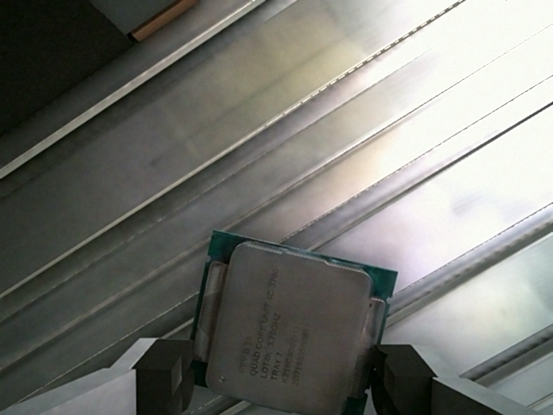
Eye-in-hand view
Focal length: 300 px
### Please tell me the depth of the surface at (x=319, y=207) as seen from the camera. A rough figure will do.
around 11 centimeters

### which one closer to camera, the surface at (x=218, y=123) or the cpu near (x=256, y=334)?
the cpu near (x=256, y=334)

### Not the pixel distance, the real one: how far is the surface at (x=12, y=168) from the cpu near (x=256, y=334)? A rough figure will do.
around 12 centimeters

### Give me the depth of the surface at (x=9, y=79). A rough figure will do.
around 9 centimeters

### Let me check the distance from the surface at (x=9, y=79) to the surface at (x=245, y=203). A rough figure will do.
around 8 centimeters

### Please tell me the depth of the surface at (x=500, y=237) as seen from the camera. A rough figure will do.
around 12 centimeters

### How far does the surface at (x=500, y=237) sit from the surface at (x=218, y=123)? A rough figure will do.
around 12 centimeters

### Please give distance of the surface at (x=44, y=11) from the surface at (x=319, y=207). A rough figure will do.
around 10 centimeters

